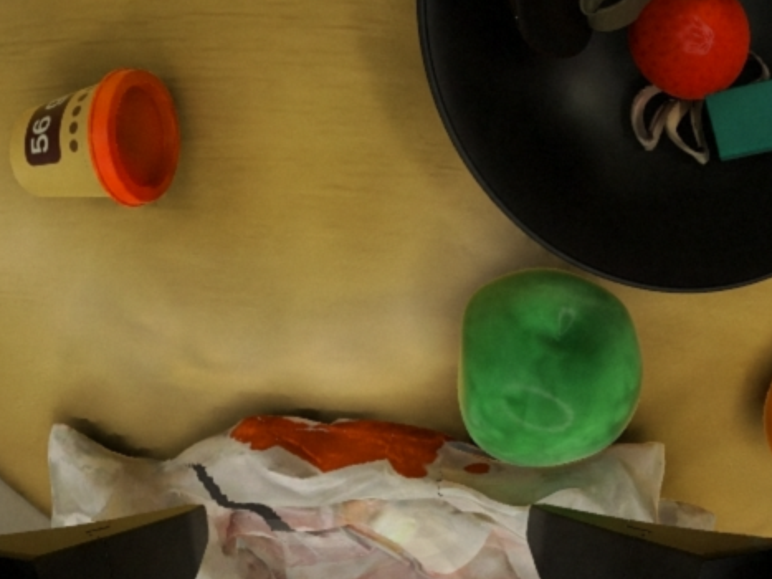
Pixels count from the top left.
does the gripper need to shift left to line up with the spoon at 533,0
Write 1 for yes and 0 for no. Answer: 0
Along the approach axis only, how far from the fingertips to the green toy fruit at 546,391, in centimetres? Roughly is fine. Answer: 5
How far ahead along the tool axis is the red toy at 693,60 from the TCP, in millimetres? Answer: 30
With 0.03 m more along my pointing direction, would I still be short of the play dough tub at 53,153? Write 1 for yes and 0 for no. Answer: 1
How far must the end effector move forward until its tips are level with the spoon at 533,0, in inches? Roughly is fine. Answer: 2
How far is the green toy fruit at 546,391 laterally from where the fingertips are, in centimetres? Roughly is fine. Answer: right 6
